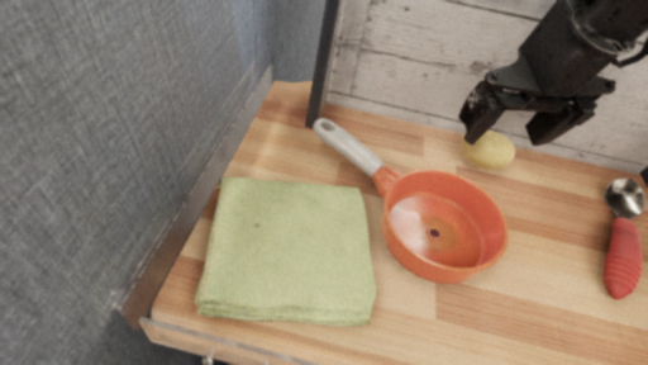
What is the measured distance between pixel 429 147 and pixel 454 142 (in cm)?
3.0

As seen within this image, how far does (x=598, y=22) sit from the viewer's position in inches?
7.81

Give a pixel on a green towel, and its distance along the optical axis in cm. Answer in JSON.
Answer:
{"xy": [292, 240], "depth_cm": 23.4}

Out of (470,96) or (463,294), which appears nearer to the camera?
(463,294)

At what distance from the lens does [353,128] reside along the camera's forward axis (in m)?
0.339

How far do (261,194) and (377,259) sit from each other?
94 millimetres

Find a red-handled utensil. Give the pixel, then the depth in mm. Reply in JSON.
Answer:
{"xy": [618, 278], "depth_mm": 250}

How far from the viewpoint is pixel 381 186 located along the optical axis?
0.262m

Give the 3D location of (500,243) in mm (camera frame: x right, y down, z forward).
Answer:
(120, 42, 242)

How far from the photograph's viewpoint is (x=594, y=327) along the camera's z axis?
235 mm

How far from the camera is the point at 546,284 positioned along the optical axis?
0.828 feet

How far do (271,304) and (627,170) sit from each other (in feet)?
1.208

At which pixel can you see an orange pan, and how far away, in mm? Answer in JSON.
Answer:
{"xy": [468, 232], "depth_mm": 270}

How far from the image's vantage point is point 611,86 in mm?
252

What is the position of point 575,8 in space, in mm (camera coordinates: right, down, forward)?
(155, -107, 218)

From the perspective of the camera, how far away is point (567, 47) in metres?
0.219

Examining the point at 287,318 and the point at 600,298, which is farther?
the point at 600,298

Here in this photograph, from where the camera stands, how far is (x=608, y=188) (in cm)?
31.9

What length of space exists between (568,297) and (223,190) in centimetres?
25.5

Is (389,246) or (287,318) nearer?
(287,318)
